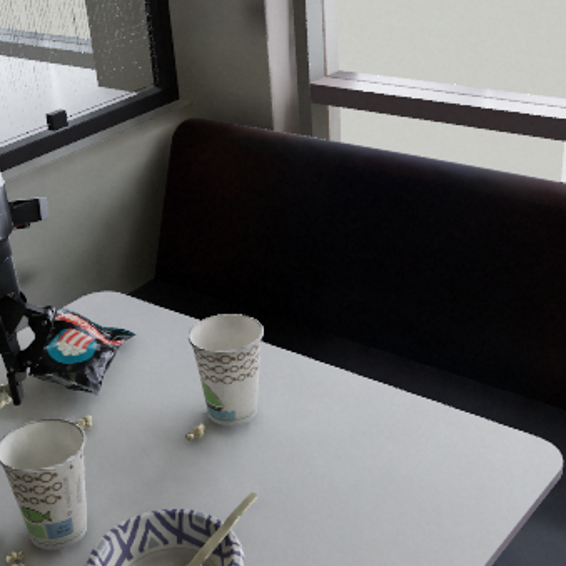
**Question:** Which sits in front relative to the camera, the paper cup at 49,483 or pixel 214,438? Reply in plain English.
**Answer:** That's the paper cup at 49,483.

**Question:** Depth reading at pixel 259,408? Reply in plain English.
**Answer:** 47.4 inches or so.

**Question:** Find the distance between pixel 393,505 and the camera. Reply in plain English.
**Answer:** Maybe 40.7 inches.

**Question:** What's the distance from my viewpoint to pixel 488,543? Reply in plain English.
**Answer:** Around 38.4 inches.

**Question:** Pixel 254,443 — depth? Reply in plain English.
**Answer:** Looks like 44.9 inches.

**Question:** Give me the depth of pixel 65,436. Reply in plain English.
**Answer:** Depth: 39.7 inches.

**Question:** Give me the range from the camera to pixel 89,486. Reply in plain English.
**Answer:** It's about 42.7 inches away.

